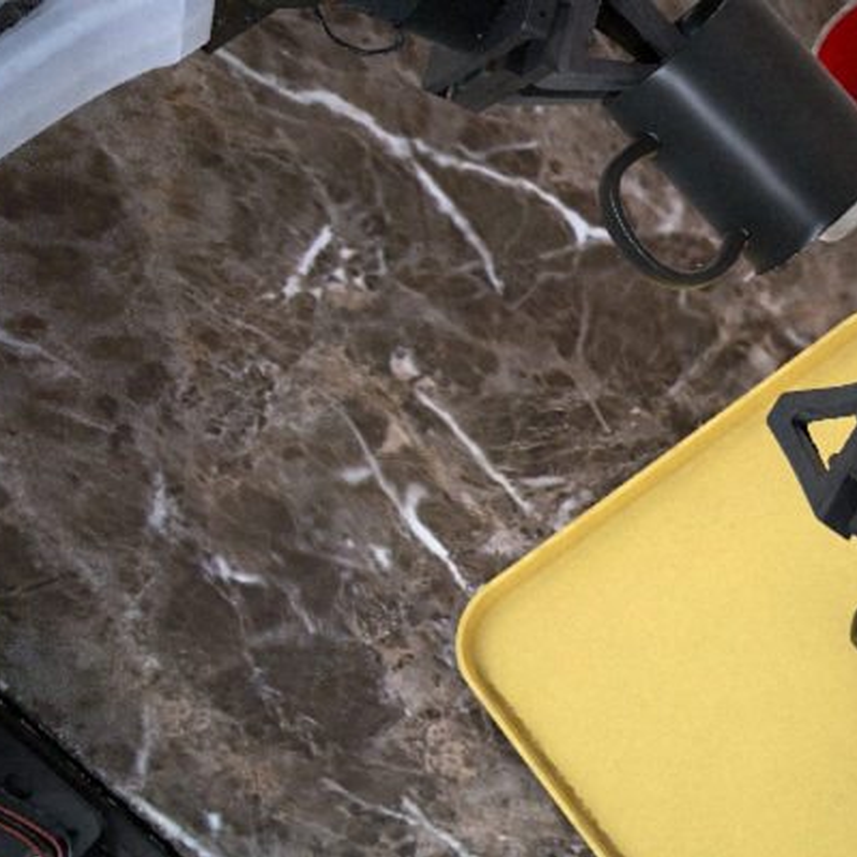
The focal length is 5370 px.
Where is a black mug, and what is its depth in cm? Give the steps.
Pixel: (757, 160)
Endpoints: (616, 244), (821, 64)
Span in pixels = √((821 - 616)² + (244 - 64)²) = 273 px
Physical span ≈ 11.6 cm
Distance = focal length × physical span / span in pixels = 5370 × 11.6 / 273 = 228.2 cm
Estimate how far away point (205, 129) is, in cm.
251.8
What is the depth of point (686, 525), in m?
2.40
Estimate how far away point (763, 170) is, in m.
2.24
